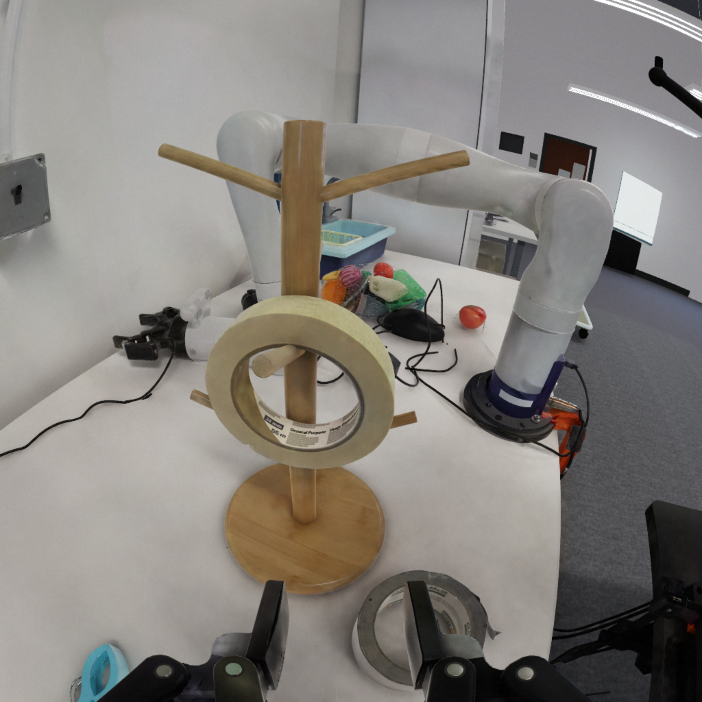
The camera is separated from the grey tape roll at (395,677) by 17.0 cm.
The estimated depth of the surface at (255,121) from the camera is 35.4 cm.
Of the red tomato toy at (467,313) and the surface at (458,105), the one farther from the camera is the surface at (458,105).
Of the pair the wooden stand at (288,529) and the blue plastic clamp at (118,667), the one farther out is the wooden stand.
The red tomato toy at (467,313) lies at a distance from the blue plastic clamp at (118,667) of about 78.3 cm.
